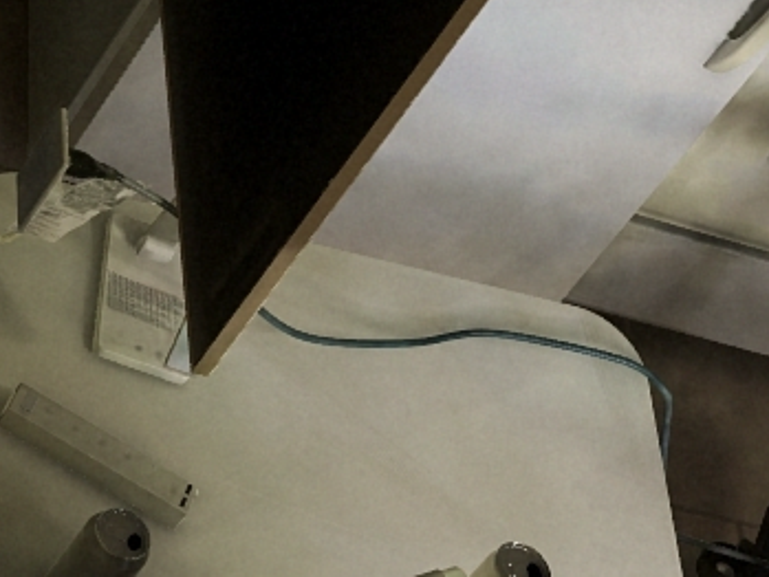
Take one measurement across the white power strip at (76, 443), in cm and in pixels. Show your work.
True span ~ 20.2 cm
Endpoints: (7, 402), (189, 509)
Apparent span = sqrt((189 - 7)**2 + (509 - 402)**2) = 211 px
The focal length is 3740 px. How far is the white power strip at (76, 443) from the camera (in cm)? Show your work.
Depth = focal length * true span / apparent span = 3740 * 20.2 / 211 = 358.0 cm
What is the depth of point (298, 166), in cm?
295.8
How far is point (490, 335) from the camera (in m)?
3.94
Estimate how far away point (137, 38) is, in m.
4.55
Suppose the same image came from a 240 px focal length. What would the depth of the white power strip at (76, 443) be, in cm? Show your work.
Depth = focal length * true span / apparent span = 240 * 20.2 / 211 = 23.0 cm
